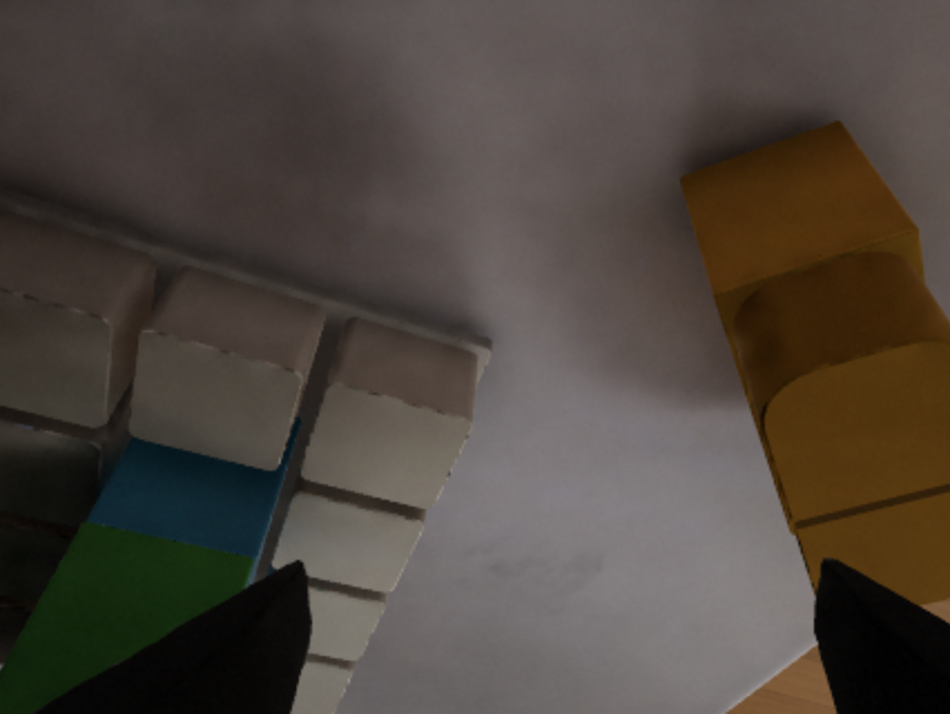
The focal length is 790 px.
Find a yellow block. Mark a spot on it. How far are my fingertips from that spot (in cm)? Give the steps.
Where the fingertips would meet: pixel (568, 612), depth: about 9.5 cm
Yellow block: pixel (906, 398), depth: about 10.2 cm
Ahead = object depth - fingertip depth = 10.2 - 9.5 = 0.7 cm
Right of the fingertips: about 4.4 cm
Down from the fingertips: about -2.5 cm
Distance = sqrt(ahead^2 + right^2 + down^2) = sqrt(0.7^2 + 4.4^2 + (-2.5)^2) = 5.1 cm
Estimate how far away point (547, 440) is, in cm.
18.7
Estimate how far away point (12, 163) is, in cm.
14.0
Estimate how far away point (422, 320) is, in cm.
16.2
